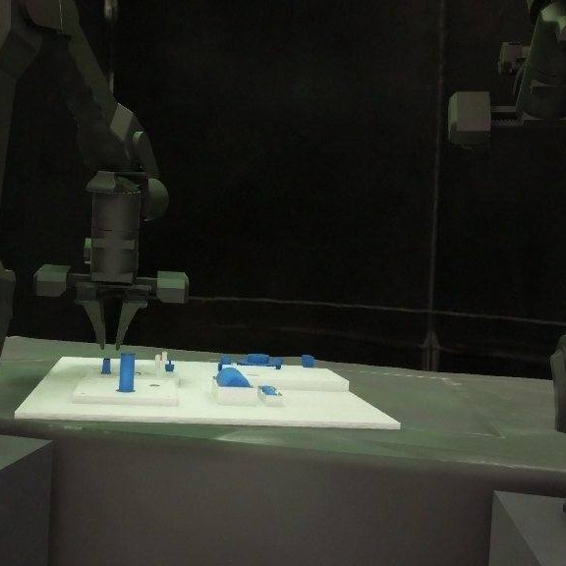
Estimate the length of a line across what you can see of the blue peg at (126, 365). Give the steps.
Real size ≈ 4.3 cm
Edge pixels: (125, 391), (128, 351)
Size in the image = sqrt((128 - 125)^2 + (391 - 351)^2) = 40 px
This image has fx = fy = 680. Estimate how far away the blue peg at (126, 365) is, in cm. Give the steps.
Depth = focal length * real size / size in the image = 680 * 4.3 / 40 = 73.1 cm
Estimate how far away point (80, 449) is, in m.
0.618
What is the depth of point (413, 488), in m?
0.563
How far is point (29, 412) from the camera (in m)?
0.651
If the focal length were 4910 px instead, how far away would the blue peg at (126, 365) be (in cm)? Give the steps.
Depth = focal length * real size / size in the image = 4910 * 4.3 / 40 = 527.8 cm
